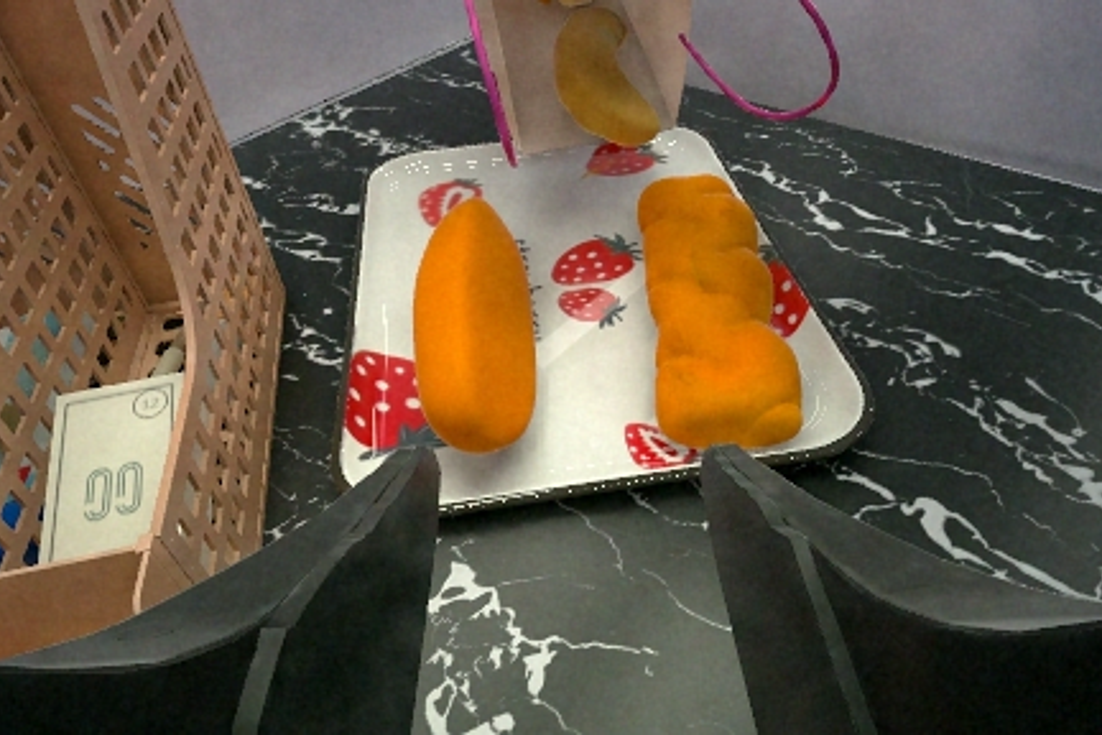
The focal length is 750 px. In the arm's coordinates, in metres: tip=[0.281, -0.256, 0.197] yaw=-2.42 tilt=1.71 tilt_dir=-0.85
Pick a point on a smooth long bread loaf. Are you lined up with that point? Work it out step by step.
Smooth long bread loaf: at (483, 394)
Going straight down, the gripper lands: below the image
Error right in the image ≈ -0.039 m
Error up in the image ≈ 0.136 m
Image right, in the arm's axes = (cos(yaw), sin(yaw)) = (cos(-2.42), sin(-2.42)) = (-0.751, -0.661)
Image up, in the arm's axes = (-sin(yaw), cos(yaw)) = (0.661, -0.751)
Move = error right * image right + error up * image up = -0.039 * (-0.751, -0.661) + 0.136 * (0.661, -0.751) = (0.119, -0.076) m
Target = tip + move = (0.281, -0.256) + (0.119, -0.076) = (0.400, -0.332) m
Length of the move = sqrt(0.119^2 + (-0.076)^2) = 0.141 m
Lined up (within 0.02 m)? 0.141 >= 0.02, so no
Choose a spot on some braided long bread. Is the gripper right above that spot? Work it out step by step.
Braided long bread: at (720, 348)
Going straight down, the gripper lands: below the image
Error right in the image ≈ 0.072 m
Error up in the image ≈ 0.177 m
Image right, in the arm's axes = (cos(yaw), sin(yaw)) = (cos(-2.42), sin(-2.42)) = (-0.751, -0.661)
Image up, in the arm's axes = (-sin(yaw), cos(yaw)) = (0.661, -0.751)
Move = error right * image right + error up * image up = 0.072 * (-0.751, -0.661) + 0.177 * (0.661, -0.751) = (0.063, -0.181) m
Target = tip + move = (0.281, -0.256) + (0.063, -0.181) = (0.344, -0.437) m
Length of the move = sqrt(0.063^2 + (-0.181)^2) = 0.192 m
Lined up (within 0.02 m)? 0.192 >= 0.02, so no
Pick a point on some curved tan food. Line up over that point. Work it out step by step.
Curved tan food: at (595, 98)
Going straight down, the gripper lands: below the image
Error right in the image ≈ 0.023 m
Error up in the image ≈ 0.366 m
Image right, in the arm's axes = (cos(yaw), sin(yaw)) = (cos(-2.42), sin(-2.42)) = (-0.751, -0.661)
Image up, in the arm's axes = (-sin(yaw), cos(yaw)) = (0.661, -0.751)
Move = error right * image right + error up * image up = 0.023 * (-0.751, -0.661) + 0.366 * (0.661, -0.751) = (0.225, -0.290) m
Target = tip + move = (0.281, -0.256) + (0.225, -0.290) = (0.506, -0.546) m
Length of the move = sqrt(0.225^2 + (-0.290)^2) = 0.367 m
Lined up to begin with (within 0.02 m)? 0.367 >= 0.02, so no
